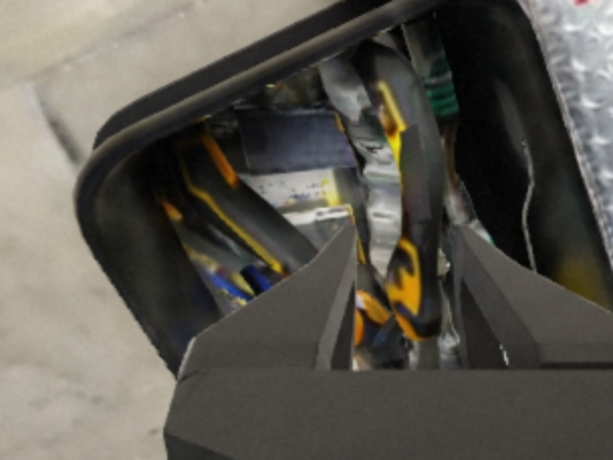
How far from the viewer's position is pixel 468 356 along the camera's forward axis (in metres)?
0.15

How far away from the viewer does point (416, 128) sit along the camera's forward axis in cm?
16.3

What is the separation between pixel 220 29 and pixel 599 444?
0.14 metres

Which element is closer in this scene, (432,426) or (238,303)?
(432,426)

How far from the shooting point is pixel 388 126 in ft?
0.54

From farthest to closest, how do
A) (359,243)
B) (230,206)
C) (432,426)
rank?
(359,243), (230,206), (432,426)

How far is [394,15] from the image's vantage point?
0.14 meters

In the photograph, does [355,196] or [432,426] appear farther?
[355,196]

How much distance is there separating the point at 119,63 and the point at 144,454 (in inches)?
5.01

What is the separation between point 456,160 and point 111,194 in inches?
4.00

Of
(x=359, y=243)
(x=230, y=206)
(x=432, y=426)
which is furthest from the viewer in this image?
(x=359, y=243)

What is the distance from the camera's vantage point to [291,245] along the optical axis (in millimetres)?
190

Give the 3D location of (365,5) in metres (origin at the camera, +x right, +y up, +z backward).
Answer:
(0.016, 0.061, -0.186)

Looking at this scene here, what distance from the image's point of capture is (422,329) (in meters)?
0.19

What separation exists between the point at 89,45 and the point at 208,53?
0.03 meters

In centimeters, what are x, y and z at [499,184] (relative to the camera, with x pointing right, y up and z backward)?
(6.0, 1.4, -21.0)

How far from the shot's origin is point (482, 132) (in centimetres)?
20.1

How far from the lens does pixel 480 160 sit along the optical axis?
209mm

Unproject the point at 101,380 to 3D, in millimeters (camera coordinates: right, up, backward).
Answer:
(-62, -45, -224)

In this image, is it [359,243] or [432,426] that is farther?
[359,243]

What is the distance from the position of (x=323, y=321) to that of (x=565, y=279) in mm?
121

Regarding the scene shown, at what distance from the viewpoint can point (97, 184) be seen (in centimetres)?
14.8

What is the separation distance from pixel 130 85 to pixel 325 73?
0.175 feet
